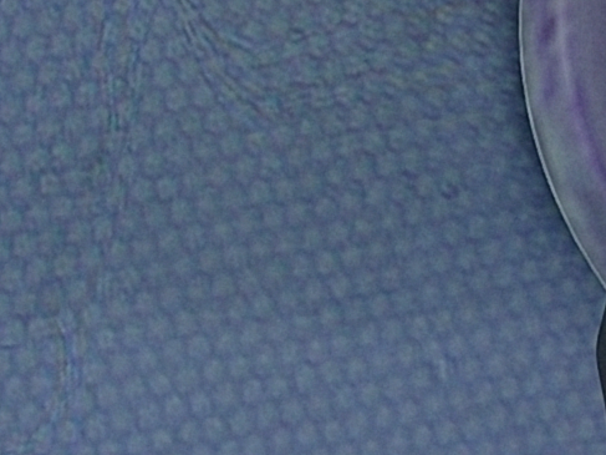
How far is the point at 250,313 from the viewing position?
26.1cm

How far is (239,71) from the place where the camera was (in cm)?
26.8

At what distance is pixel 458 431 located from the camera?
0.264 m

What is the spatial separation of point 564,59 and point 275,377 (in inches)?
3.23

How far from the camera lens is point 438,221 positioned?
0.880 ft

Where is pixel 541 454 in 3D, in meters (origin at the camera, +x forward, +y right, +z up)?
(0.265, 0.046, -0.044)

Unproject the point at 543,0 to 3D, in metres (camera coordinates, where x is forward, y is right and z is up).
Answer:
(0.268, 0.047, 0.044)

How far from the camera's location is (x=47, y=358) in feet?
0.843

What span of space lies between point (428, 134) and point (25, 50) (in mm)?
83

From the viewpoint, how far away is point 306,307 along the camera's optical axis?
263 mm

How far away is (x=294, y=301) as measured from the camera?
263 millimetres

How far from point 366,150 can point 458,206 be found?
0.021 meters

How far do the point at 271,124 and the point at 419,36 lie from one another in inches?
1.38

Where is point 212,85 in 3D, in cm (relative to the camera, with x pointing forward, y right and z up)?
(26.7, -1.8, 2.8)

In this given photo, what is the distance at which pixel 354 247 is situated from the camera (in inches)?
10.45

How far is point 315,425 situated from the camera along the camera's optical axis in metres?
0.261

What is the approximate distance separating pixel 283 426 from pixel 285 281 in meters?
0.028
